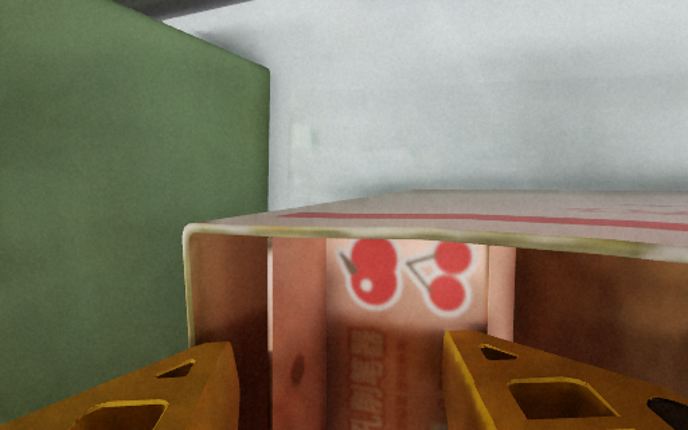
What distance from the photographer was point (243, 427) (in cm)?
10.5

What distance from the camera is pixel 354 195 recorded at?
0.18 meters

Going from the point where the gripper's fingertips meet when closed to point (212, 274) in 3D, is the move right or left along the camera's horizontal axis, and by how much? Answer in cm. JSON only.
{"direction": "left", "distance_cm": 2.4}

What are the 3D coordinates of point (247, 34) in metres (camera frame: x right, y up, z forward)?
(-0.038, 0.071, 0.199)

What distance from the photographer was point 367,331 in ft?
0.34

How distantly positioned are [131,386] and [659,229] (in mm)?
74

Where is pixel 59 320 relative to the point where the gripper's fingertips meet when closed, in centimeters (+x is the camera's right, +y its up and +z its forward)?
(-7.2, -0.2, 3.7)

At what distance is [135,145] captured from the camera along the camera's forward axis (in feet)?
0.47

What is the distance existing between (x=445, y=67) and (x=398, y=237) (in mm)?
104

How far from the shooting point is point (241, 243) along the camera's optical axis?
102 mm

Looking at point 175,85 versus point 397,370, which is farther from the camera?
point 175,85

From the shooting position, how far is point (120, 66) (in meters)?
0.14

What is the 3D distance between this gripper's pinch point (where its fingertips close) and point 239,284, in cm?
2.4

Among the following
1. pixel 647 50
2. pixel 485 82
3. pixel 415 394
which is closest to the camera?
pixel 415 394

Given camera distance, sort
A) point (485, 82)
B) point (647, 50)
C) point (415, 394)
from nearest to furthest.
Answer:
point (415, 394)
point (647, 50)
point (485, 82)

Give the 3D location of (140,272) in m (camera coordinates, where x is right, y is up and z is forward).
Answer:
(-0.060, -0.017, 0.150)

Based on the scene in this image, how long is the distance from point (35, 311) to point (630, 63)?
0.528 ft

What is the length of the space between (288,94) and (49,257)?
10.0 cm

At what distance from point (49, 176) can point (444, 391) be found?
10.4 cm

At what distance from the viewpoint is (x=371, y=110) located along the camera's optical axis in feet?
0.56

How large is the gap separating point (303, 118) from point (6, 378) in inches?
4.69

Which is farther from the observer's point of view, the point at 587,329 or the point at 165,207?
the point at 165,207

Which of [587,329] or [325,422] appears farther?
[587,329]

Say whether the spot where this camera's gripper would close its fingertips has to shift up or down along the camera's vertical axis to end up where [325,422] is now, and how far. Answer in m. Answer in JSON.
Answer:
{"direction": "down", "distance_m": 0.018}

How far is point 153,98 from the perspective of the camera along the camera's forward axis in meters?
0.15

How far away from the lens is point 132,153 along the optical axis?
144mm

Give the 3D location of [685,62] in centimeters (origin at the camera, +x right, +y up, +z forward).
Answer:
(8.3, 3.7, 12.3)
